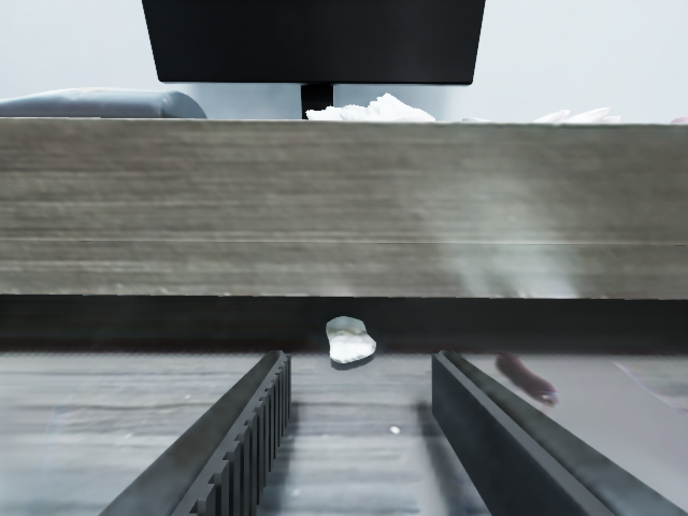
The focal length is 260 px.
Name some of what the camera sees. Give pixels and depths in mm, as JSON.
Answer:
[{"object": "small white tissue", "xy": [345, 335], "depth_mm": 135}]

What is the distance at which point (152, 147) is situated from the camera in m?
0.082

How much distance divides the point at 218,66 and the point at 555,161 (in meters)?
0.532

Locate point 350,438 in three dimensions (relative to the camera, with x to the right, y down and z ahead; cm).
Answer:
(0.3, 6.8, 9.7)

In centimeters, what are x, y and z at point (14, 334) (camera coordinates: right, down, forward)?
(-19.4, 4.5, 15.2)

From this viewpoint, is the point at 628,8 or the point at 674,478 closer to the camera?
the point at 674,478

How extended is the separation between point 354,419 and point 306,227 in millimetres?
79

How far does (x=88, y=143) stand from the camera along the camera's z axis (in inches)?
3.19

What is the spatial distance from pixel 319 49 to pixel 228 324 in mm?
465

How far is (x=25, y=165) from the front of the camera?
0.083 m

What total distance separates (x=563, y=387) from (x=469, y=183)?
0.361 feet

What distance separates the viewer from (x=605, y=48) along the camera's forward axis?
0.572 meters

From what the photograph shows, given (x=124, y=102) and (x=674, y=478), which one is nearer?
(x=674, y=478)

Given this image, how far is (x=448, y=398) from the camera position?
0.072 meters

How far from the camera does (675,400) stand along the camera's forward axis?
0.374 ft

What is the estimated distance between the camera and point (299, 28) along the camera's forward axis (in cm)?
41.4

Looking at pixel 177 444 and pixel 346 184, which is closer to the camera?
pixel 177 444

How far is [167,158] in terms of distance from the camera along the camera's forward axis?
83 millimetres
